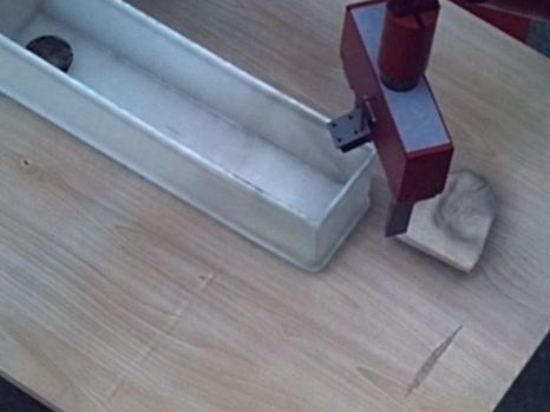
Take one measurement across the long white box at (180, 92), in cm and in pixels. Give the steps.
Physical span ≈ 14.2 cm
Endpoints: (135, 172), (206, 49)
Span in pixels = √((206 − 135)² + (172 − 49)²) = 142 px
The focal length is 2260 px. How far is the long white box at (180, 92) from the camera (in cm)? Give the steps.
Distance = focal length × physical span ÷ span in pixels = 2260 × 14.2 ÷ 142 = 226.0 cm
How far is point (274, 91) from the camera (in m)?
2.153
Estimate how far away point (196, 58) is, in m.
2.190
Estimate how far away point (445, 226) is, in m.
2.173
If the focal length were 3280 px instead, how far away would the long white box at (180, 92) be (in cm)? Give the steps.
Distance = focal length × physical span ÷ span in pixels = 3280 × 14.2 ÷ 142 = 328.0 cm
